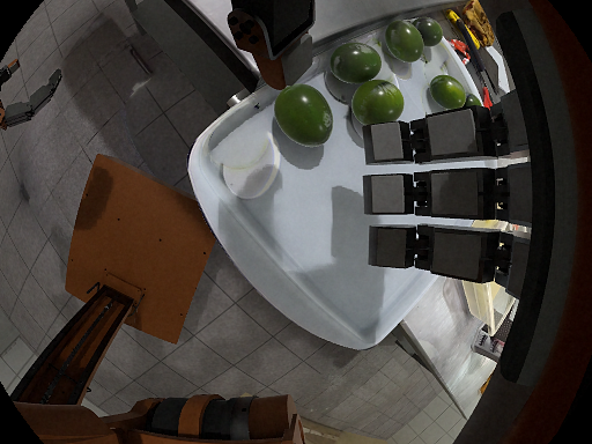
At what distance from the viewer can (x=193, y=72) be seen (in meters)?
0.752

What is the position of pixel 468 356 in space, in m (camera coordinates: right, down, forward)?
(0.498, 0.388, 0.455)

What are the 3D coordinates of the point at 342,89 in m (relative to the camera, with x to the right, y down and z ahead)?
(0.051, -0.143, 0.219)

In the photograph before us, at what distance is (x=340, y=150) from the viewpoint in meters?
0.229

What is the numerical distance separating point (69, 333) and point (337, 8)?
0.884 m

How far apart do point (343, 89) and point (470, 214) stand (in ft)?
0.604

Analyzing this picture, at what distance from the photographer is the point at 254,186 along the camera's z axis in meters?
0.208

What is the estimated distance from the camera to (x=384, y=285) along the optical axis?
276 mm

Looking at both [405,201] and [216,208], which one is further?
[216,208]

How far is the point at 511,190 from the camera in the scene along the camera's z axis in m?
0.081

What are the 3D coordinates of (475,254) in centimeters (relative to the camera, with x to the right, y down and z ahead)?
(10.4, 1.9, 10.5)

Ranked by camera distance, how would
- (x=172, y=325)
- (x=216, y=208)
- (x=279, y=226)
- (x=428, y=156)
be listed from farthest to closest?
(x=172, y=325)
(x=279, y=226)
(x=216, y=208)
(x=428, y=156)

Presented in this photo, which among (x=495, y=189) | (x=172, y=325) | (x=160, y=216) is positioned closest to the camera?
(x=495, y=189)

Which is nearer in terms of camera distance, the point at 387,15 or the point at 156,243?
the point at 387,15

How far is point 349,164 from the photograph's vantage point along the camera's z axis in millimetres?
234

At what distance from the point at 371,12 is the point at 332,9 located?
0.055 meters

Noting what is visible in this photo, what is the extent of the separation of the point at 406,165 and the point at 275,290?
0.211 meters

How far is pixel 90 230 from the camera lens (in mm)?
643

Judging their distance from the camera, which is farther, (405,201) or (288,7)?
(405,201)

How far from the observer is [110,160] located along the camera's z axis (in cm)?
63.6

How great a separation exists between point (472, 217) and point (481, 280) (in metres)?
0.038

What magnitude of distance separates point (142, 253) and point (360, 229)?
808 millimetres

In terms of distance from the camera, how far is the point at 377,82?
0.607ft
